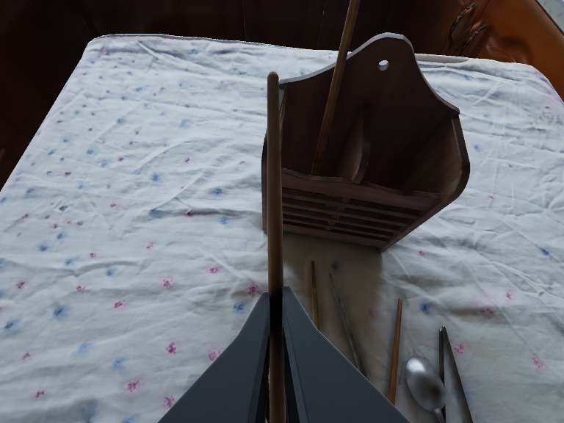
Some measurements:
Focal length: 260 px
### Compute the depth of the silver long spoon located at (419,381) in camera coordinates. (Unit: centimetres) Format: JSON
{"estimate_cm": 22.8}

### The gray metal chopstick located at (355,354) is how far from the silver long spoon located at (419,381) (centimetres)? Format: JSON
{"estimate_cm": 5.8}

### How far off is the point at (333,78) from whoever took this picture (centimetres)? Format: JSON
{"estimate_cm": 18.0}

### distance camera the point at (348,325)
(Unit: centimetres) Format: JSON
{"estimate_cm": 24.9}

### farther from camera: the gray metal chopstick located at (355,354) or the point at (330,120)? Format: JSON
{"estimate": "gray metal chopstick located at (355,354)"}

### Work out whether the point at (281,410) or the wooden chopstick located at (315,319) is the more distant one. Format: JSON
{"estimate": "wooden chopstick located at (315,319)"}

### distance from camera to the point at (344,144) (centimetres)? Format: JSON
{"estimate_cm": 24.5}

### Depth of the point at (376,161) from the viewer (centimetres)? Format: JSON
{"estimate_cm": 26.0}

